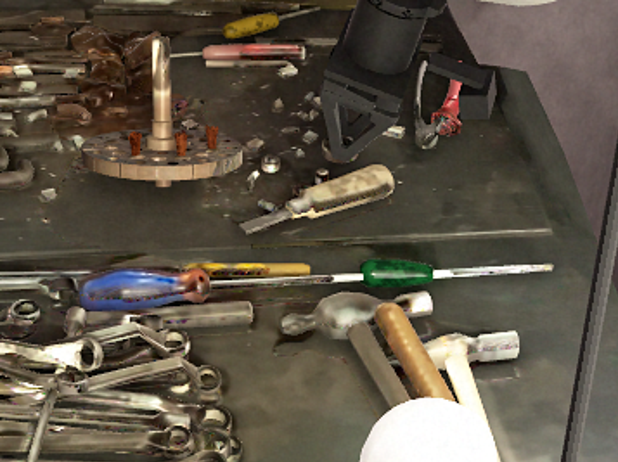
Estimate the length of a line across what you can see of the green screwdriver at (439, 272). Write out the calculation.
Physical size ≈ 13.5 cm
Opposite edges: (358, 272), (521, 272)
Size in pixels = 521 − 358 = 163 px
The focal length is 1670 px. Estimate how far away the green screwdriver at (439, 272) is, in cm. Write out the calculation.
Distance from the camera = focal length × physical size ÷ size in pixels = 1670 × 13.5 ÷ 163 = 138.3 cm
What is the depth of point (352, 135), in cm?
142.9
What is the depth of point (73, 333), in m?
1.221
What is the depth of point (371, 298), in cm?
128.8
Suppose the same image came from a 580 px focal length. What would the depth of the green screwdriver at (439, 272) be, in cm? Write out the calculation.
Distance from the camera = focal length × physical size ÷ size in pixels = 580 × 13.5 ÷ 163 = 48.0 cm
